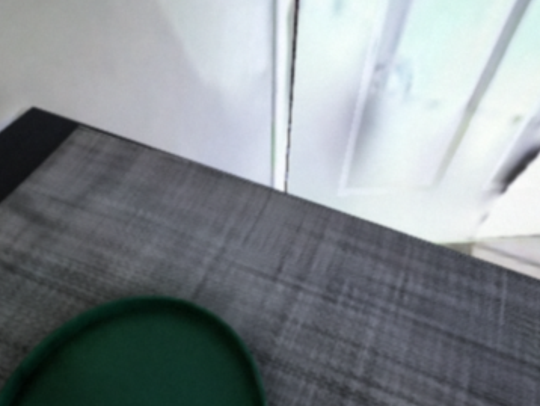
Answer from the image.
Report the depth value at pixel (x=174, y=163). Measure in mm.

Looks like 205 millimetres.

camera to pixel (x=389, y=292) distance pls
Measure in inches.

Close to 6.4 inches.

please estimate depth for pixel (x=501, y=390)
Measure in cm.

Estimated at 13.8 centimetres.

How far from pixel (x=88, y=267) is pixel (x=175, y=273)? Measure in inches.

Straight line: 1.4 inches.

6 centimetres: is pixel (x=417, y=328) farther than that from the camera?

Yes

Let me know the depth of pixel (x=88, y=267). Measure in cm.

The depth is 16.8 centimetres.

